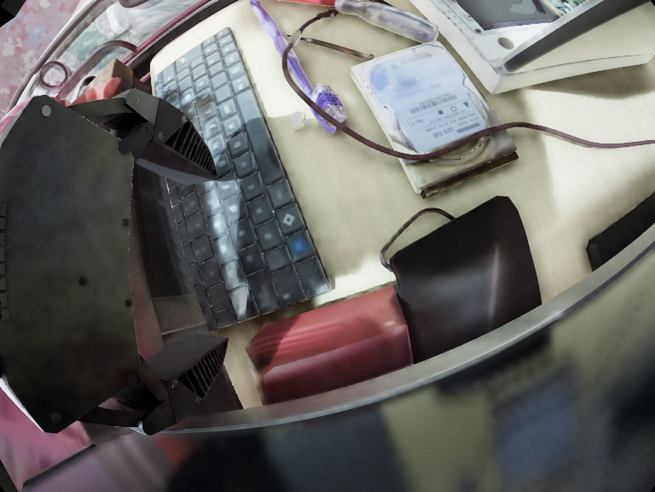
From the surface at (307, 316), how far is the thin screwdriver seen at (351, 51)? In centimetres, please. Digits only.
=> 18.2
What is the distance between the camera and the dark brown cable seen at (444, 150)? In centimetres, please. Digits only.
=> 14.2
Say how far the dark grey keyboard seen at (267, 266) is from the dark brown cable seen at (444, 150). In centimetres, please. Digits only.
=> 12.4
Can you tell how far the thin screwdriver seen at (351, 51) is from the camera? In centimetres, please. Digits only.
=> 16.8
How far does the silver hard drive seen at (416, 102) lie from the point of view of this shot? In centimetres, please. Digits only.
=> 15.1
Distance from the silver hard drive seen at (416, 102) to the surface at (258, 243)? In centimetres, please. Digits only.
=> 13.1
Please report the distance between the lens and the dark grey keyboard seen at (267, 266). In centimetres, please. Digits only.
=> 16.5
